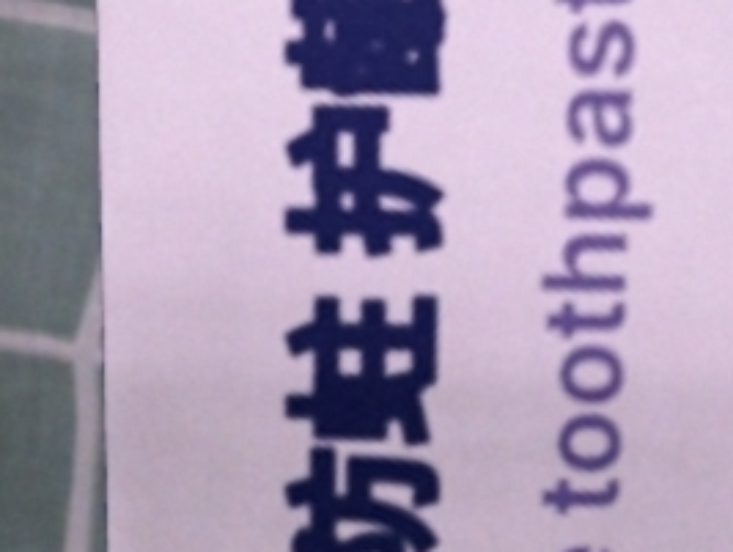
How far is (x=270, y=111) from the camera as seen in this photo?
115 mm

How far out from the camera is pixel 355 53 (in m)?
0.114

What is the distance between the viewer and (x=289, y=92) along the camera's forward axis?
115 mm

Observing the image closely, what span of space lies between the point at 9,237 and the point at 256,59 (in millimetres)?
109

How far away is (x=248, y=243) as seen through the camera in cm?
11.6

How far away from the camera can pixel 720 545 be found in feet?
0.382

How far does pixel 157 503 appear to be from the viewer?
0.119 m

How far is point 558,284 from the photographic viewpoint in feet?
0.377

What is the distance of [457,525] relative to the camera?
11.7 cm

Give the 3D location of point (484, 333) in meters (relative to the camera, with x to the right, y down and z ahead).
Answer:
(0.007, 0.004, 0.116)

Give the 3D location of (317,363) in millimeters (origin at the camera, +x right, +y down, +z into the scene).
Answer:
(-3, 5, 117)

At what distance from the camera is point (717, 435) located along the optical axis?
11.5 centimetres

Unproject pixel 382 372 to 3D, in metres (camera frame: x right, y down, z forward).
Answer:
(0.001, 0.006, 0.117)

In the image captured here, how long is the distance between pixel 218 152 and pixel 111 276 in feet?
0.033
